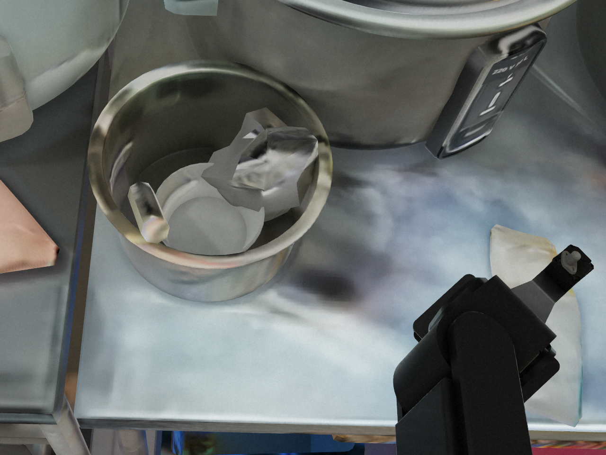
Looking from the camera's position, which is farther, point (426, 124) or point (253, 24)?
point (426, 124)

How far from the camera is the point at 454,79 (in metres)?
0.756

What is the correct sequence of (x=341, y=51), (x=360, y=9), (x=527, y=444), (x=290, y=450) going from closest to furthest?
(x=527, y=444)
(x=360, y=9)
(x=341, y=51)
(x=290, y=450)

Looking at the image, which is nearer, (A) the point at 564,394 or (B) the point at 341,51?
(B) the point at 341,51

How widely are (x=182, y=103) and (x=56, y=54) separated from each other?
124 mm

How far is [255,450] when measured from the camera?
1330 millimetres

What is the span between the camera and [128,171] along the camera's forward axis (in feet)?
2.665

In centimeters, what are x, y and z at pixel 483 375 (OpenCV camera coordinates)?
(10.6, 8.7, 48.7)

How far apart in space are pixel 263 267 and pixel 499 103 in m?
0.285

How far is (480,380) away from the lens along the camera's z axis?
484 millimetres

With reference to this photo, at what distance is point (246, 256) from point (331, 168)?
0.379 feet

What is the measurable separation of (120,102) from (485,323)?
0.391m

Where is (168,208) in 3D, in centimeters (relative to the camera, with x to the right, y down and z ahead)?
(-12.5, -1.7, 77.7)

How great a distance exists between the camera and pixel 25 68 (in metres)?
0.761

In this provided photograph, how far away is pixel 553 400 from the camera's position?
2.592 feet

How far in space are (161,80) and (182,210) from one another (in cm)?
12.3

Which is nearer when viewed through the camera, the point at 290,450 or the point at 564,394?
the point at 564,394

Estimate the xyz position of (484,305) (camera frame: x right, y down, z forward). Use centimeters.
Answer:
(11.8, 5.1, 54.4)

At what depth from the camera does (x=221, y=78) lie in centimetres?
77.6

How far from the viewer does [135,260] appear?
0.767 m

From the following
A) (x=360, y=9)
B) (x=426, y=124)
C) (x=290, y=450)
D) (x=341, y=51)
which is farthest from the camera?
(x=290, y=450)

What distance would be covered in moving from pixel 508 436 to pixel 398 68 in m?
0.365

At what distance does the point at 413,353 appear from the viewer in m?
0.533
